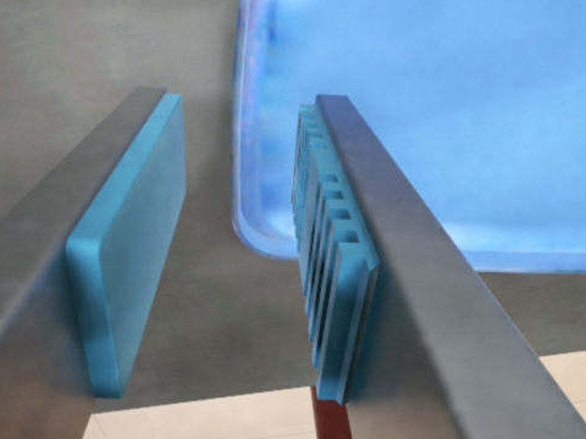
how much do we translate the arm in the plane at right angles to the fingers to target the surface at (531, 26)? 0.063 m to the right, 0.020 m up
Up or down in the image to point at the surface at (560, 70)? up
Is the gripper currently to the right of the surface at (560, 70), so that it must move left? no
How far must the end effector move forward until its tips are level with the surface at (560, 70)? 0.022 m
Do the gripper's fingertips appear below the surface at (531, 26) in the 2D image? yes
